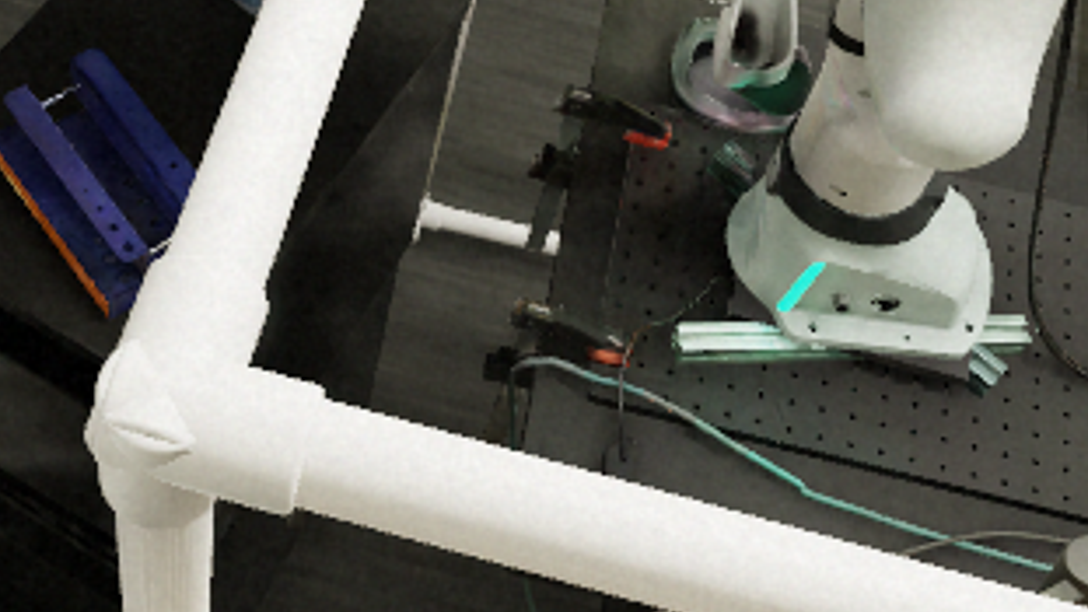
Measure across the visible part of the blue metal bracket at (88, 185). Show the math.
True size: about 13.0 cm
Opposite edges: (38, 222), (164, 130)
Size in pixels = sqrt((164 - 38)^2 + (222 - 130)^2) = 156 px
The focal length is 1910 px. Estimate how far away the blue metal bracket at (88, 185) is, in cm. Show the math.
Depth = focal length * true size / size in pixels = 1910 * 13.0 / 156 = 159.2 cm
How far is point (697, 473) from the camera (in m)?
1.522
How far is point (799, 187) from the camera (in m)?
1.479
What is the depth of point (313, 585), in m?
2.451
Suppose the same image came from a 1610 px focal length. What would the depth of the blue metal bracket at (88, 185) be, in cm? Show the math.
Depth = focal length * true size / size in pixels = 1610 * 13.0 / 156 = 134.2 cm
